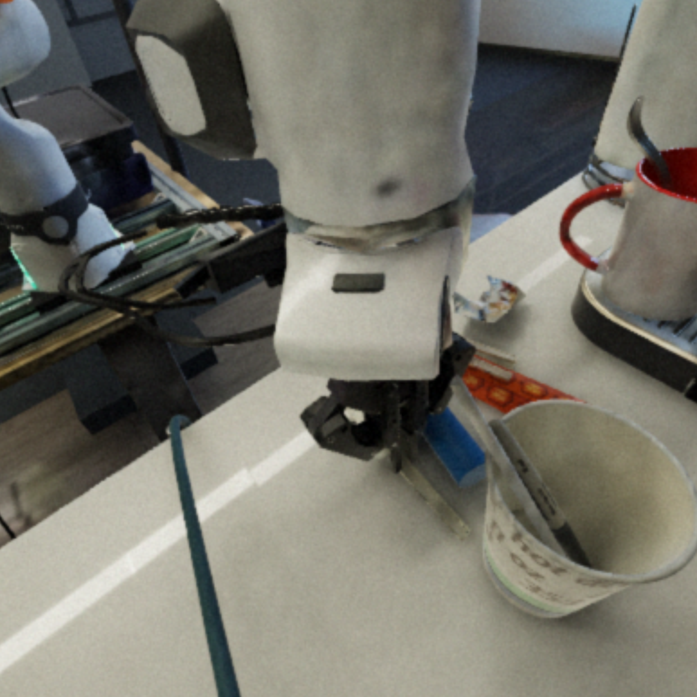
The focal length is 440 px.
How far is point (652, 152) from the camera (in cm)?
33.4
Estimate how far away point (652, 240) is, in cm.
32.7
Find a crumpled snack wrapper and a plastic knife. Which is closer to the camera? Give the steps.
Crumpled snack wrapper: pixel (505, 298), depth ~ 42.5 cm
Plastic knife: pixel (445, 508), depth ~ 31.4 cm
Compare the depths: 31.4 < 42.5
Answer: plastic knife
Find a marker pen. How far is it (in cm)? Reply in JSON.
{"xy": [541, 490], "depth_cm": 23.6}
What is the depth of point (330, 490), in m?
0.337
